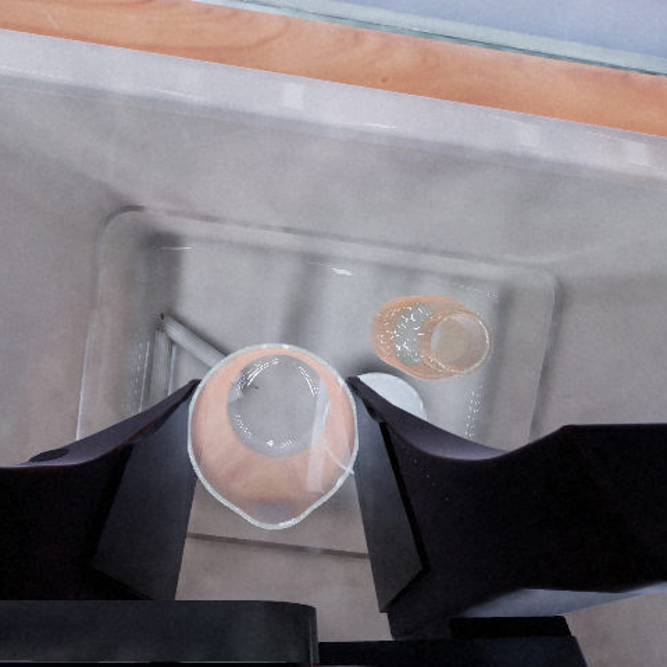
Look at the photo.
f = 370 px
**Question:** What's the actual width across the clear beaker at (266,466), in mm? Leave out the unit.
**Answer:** 56

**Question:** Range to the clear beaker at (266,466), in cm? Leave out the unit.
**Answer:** 16.4

